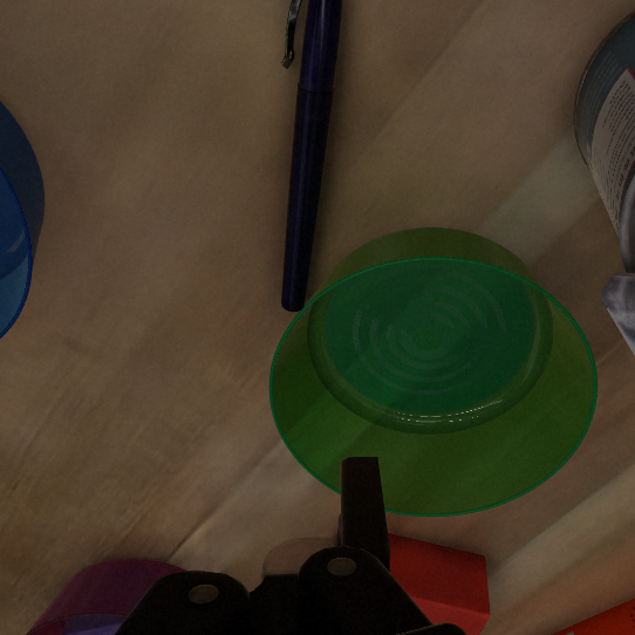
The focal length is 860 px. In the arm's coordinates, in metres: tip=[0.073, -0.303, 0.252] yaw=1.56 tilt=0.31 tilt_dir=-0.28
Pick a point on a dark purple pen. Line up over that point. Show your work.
Dark purple pen: at (295, 271)
Spot straight below the gripper: (466, 150)
Error right in the picture: about -0.063 m
Error up in the picture: about -0.046 m
Picture right, in the arm's axes = (cos(yaw), sin(yaw)) = (cos(1.56), sin(1.56)) = (0.011, 1.000)
Picture up, in the arm's axes = (-sin(yaw), cos(yaw)) = (-1.000, 0.011)
Move = error right * picture right + error up * picture up = -0.063 * (0.011, 1.000) + (-0.046) * (-1.000, 0.011) = (0.045, -0.064) m
New position = tip + move = (0.073, -0.303) + (0.045, -0.064) = (0.118, -0.367) m
Distance to move = sqrt(0.045^2 + (-0.064)^2) = 0.078 m
Lined up already (within 0.02 m)? 0.078 >= 0.02, so no
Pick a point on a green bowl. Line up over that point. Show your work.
Green bowl: at (463, 429)
Spot straight below the gripper: (466, 150)
Error right in the picture: about 0.008 m
Error up in the picture: about -0.123 m
Picture right, in the arm's axes = (cos(yaw), sin(yaw)) = (cos(1.56), sin(1.56)) = (0.011, 1.000)
Picture up, in the arm's axes = (-sin(yaw), cos(yaw)) = (-1.000, 0.011)
Move = error right * picture right + error up * picture up = 0.008 * (0.011, 1.000) + (-0.123) * (-1.000, 0.011) = (0.123, 0.007) m
New position = tip + move = (0.073, -0.303) + (0.123, 0.007) = (0.196, -0.296) m
Distance to move = sqrt(0.123^2 + 0.007^2) = 0.123 m
Lined up already (within 0.02 m)? 0.123 >= 0.02, so no
